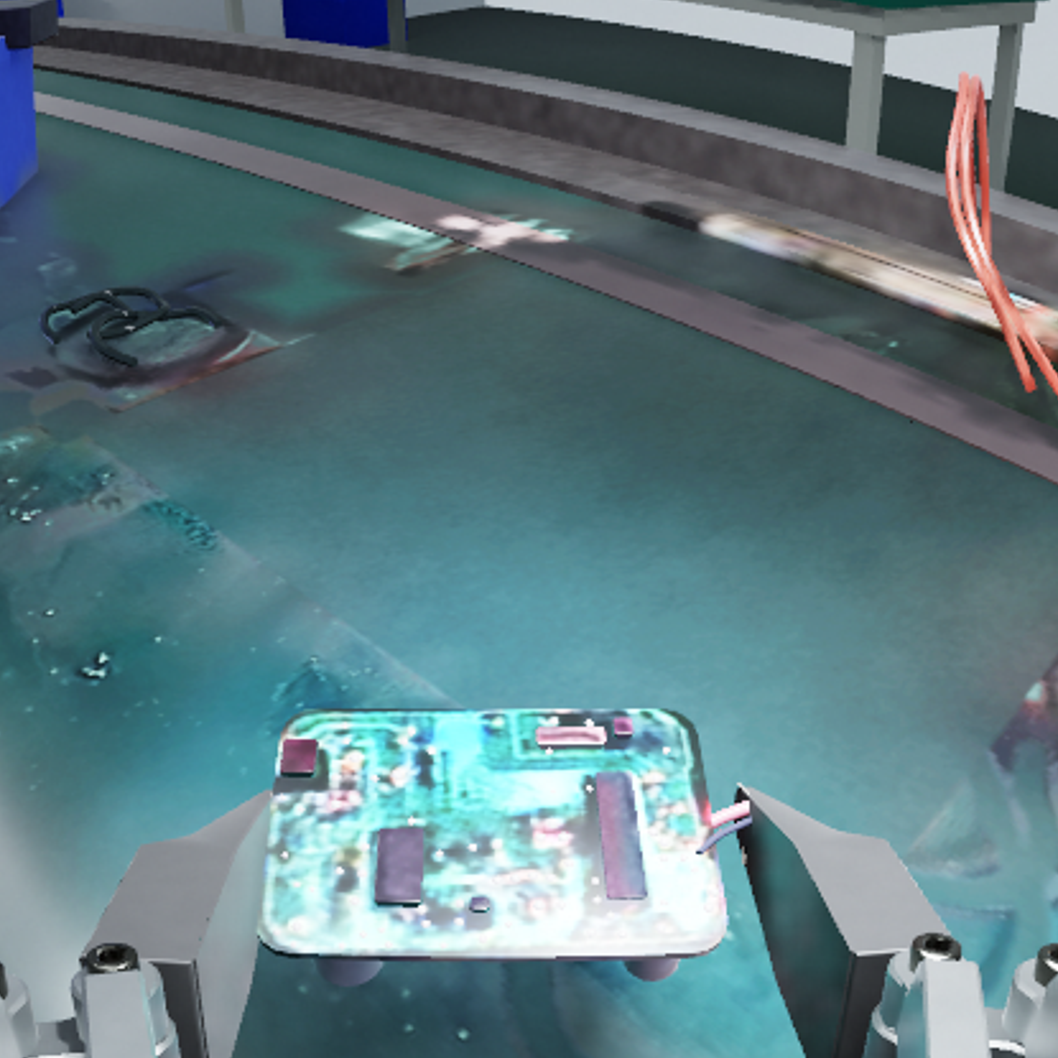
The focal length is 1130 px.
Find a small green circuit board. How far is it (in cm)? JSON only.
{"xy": [485, 819], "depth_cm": 15.8}
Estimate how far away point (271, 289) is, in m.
0.511
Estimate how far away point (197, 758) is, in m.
0.267
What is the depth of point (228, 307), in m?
0.496
